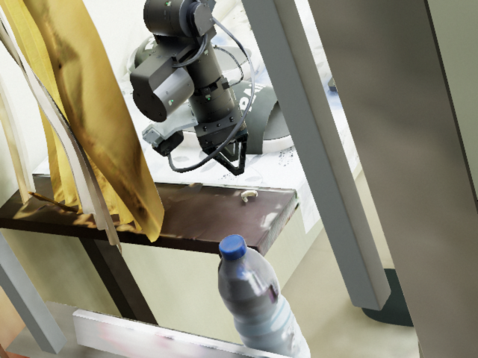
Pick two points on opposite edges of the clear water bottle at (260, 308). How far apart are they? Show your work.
Actual size ≈ 7.8 cm
Edge pixels: (233, 321), (285, 298)
Size in pixels = √((285 − 233)² + (321 − 298)²) = 57 px
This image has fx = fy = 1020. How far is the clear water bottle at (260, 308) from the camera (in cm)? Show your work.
Depth = focal length × actual size ÷ size in pixels = 1020 × 7.8 ÷ 57 = 139.6 cm
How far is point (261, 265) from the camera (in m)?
1.356
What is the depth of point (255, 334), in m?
1.395
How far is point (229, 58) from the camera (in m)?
1.767
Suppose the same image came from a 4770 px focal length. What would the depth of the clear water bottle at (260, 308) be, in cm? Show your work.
Depth = focal length × actual size ÷ size in pixels = 4770 × 7.8 ÷ 57 = 652.7 cm
